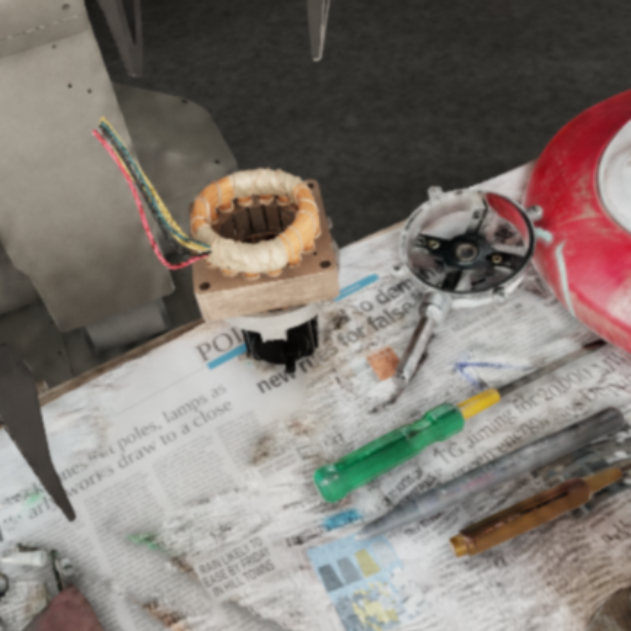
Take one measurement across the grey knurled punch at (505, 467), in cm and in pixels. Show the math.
Actual size ≈ 15.3 cm
Edge pixels: (354, 537), (622, 414)
Size in the image = √((622 - 354)² + (537 - 414)²) = 295 px
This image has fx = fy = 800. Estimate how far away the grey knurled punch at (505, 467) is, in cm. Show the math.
Distance from the camera = focal length · actual size / size in the image = 800 · 15.3 / 295 = 41.5 cm
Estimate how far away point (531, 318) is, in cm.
47.9
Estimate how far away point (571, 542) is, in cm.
39.0
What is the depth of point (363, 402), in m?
0.457
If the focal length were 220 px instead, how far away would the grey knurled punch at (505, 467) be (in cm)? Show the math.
Distance from the camera = focal length · actual size / size in the image = 220 · 15.3 / 295 = 11.4 cm
